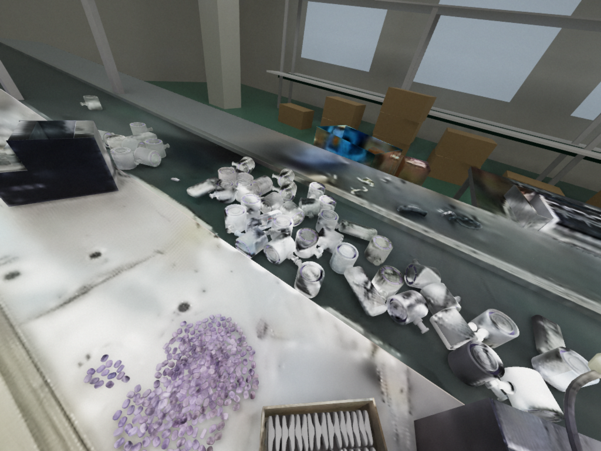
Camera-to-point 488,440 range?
~17.8 cm
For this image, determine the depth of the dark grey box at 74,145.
~44.2 cm
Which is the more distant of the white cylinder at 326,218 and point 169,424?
the white cylinder at 326,218
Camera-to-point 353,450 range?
~21.8 cm
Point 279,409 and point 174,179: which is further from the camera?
point 174,179
